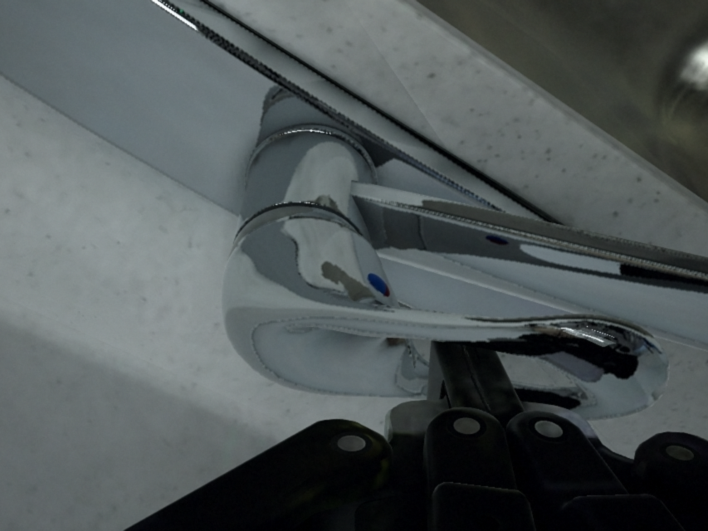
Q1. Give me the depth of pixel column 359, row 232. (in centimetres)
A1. Approximately 24 centimetres.

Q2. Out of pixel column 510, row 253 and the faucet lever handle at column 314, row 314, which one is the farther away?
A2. Pixel column 510, row 253.

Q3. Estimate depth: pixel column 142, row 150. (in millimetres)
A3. Approximately 272 millimetres.

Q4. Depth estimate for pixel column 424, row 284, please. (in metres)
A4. Approximately 0.31 metres.

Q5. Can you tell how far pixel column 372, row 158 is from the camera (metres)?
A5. Approximately 0.27 metres.

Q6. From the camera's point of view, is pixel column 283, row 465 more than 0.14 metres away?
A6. No.

